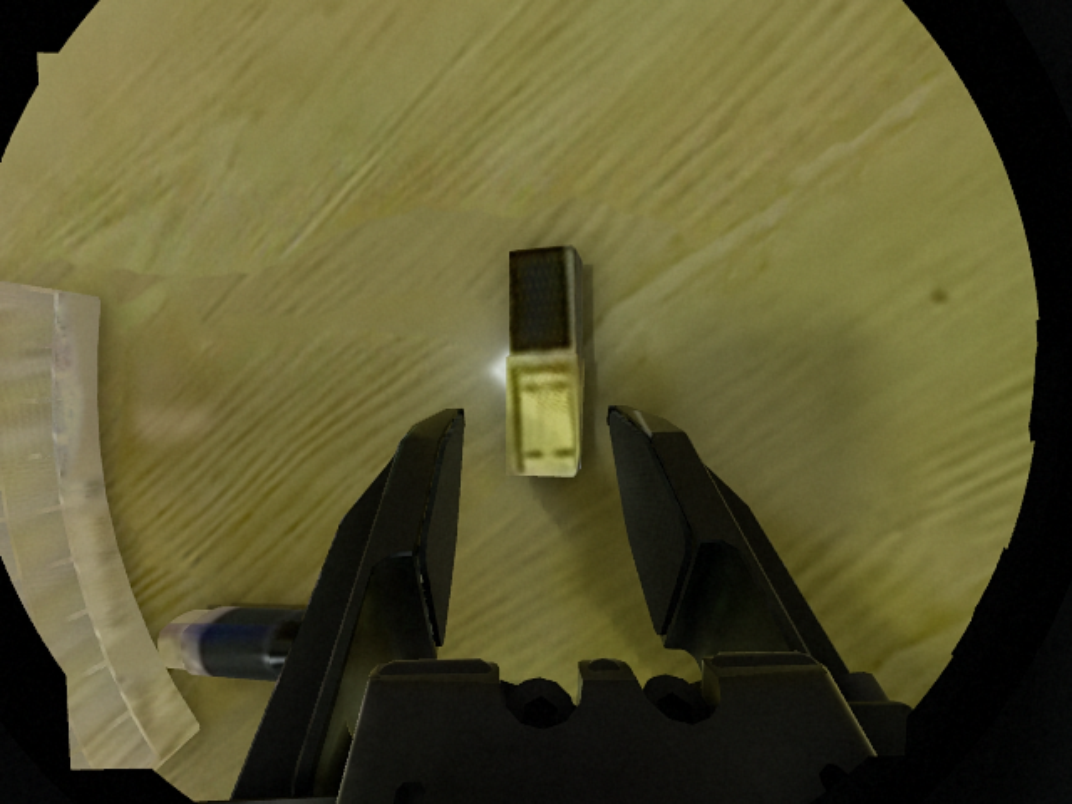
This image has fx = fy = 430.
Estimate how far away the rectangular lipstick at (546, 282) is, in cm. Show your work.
True span ≈ 2.8 cm
Edge pixels: (546, 246), (546, 341)
Apparent span = 341 − 246 = 95 px
Depth = focal length × true span ÷ apparent span = 430 × 2.8 ÷ 95 = 12.7 cm
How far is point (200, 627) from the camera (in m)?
0.16
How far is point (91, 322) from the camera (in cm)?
18.2
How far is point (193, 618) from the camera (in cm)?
16.6
